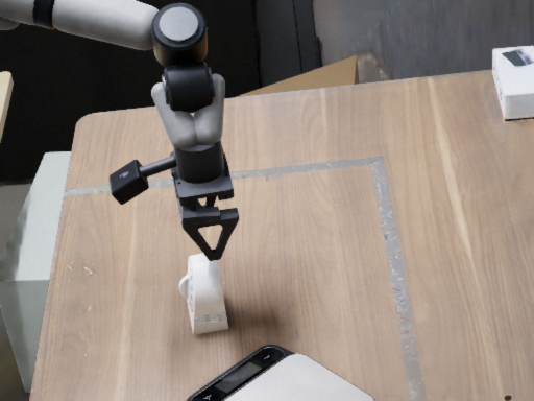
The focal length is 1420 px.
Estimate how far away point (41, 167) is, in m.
3.179
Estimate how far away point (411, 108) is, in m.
2.158
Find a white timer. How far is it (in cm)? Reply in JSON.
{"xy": [208, 278], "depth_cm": 175.2}
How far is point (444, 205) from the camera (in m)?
1.946
